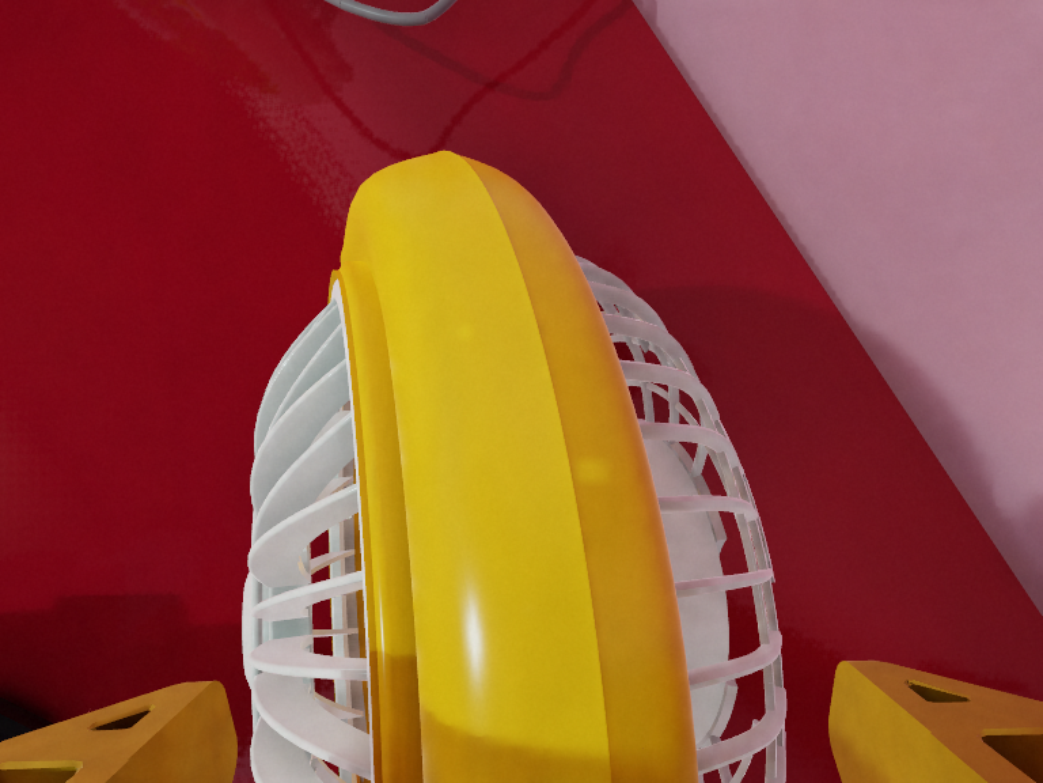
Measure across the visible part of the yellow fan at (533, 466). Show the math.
True span ≈ 10.3 cm
Edge pixels: (252, 466), (742, 466)
Span in the image = 742 - 252 = 490 px
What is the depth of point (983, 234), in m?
0.293
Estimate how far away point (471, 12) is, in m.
0.364
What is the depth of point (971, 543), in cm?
37.8
